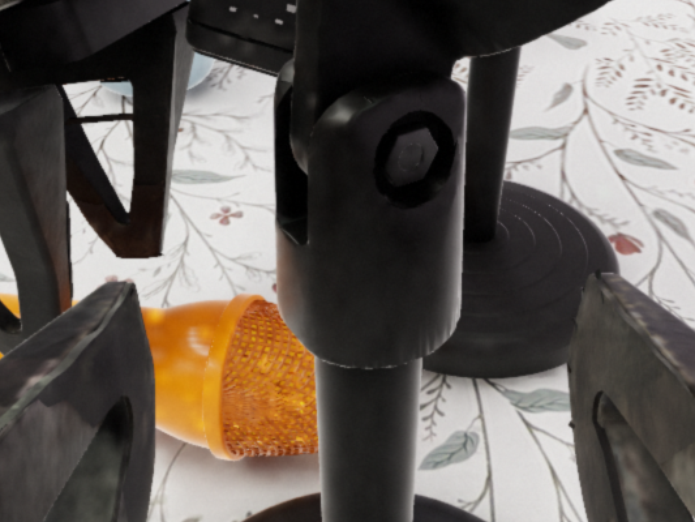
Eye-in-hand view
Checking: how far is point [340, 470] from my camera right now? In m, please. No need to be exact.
0.13 meters
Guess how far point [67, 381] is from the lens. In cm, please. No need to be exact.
7 centimeters
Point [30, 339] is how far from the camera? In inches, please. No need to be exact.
3 inches
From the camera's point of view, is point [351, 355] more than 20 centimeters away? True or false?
false
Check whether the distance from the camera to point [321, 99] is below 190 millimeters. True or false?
true
